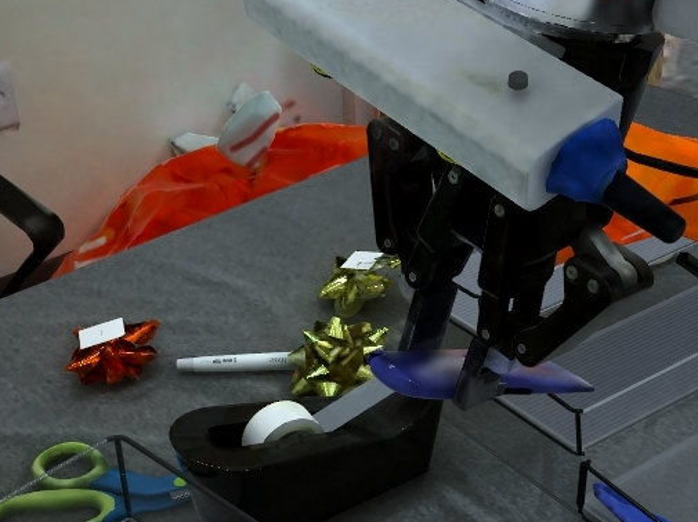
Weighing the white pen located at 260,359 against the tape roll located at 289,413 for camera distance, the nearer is the tape roll.
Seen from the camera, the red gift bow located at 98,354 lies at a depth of 74.2 centimeters.
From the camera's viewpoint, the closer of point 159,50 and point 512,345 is point 512,345.
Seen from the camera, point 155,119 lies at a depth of 232.5 centimeters.
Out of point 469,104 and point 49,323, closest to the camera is point 469,104.
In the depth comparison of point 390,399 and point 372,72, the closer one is point 372,72.
